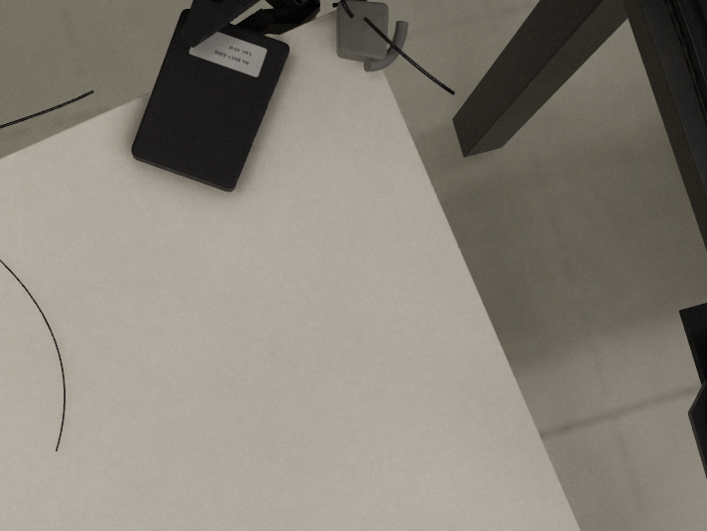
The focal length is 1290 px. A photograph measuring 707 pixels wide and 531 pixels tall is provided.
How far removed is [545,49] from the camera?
115.6cm

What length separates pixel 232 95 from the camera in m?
0.777

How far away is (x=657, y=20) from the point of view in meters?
0.809

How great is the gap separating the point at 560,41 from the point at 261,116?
42.3 cm

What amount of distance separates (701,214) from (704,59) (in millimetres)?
97

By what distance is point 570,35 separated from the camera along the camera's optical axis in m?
1.088

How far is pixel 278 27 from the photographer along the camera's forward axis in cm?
82.7

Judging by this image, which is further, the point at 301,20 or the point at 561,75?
the point at 561,75

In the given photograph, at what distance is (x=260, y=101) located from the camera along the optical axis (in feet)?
2.552

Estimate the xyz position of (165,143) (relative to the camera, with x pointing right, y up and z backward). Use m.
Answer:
(-0.112, 0.073, -0.768)

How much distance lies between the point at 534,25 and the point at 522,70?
0.077 metres

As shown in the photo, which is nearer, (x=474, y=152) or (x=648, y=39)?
(x=648, y=39)

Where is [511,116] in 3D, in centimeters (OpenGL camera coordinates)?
(16.7, 15.8, -137.0)

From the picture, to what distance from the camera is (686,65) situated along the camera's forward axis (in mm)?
807

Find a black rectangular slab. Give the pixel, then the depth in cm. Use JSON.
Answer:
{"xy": [202, 131], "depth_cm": 77.1}

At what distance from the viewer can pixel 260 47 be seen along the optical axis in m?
0.783

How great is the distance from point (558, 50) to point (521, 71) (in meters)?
0.116

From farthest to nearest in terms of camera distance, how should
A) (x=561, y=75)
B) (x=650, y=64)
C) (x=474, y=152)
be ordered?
(x=474, y=152)
(x=561, y=75)
(x=650, y=64)
